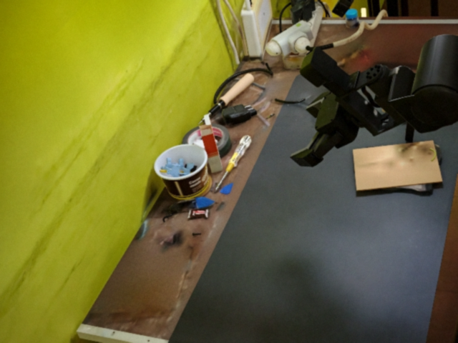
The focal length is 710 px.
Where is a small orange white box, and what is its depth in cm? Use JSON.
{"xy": [215, 153], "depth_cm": 150.6}
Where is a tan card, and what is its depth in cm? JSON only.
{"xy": [413, 161], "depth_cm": 141.1}
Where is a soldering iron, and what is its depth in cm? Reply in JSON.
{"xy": [235, 91], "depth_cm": 171.7}
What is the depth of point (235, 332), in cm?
119.8
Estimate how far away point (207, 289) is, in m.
1.284
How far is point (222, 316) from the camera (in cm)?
122.9
